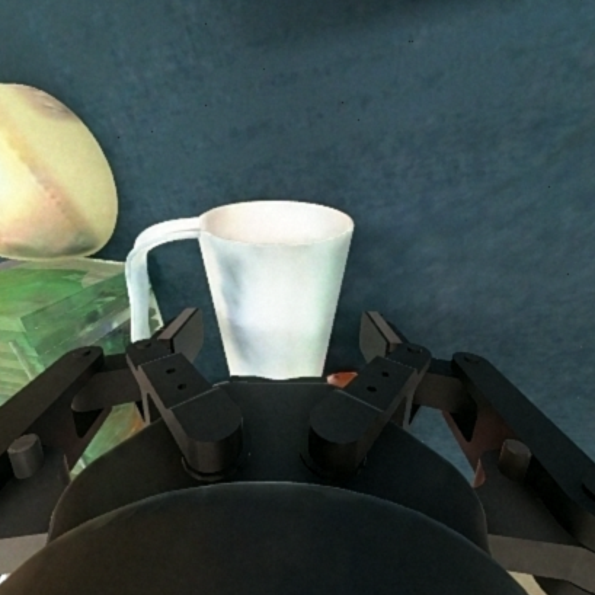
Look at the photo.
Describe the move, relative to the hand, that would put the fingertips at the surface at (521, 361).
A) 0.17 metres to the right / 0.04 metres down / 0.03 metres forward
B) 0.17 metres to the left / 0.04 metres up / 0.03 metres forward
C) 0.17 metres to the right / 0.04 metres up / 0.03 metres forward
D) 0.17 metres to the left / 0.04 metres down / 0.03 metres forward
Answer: A) 0.17 metres to the right / 0.04 metres down / 0.03 metres forward
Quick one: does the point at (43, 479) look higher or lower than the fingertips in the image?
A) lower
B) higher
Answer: A) lower
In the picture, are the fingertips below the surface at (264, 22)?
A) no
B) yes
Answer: B) yes
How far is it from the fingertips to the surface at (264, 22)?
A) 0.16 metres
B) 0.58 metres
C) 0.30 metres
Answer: A) 0.16 metres
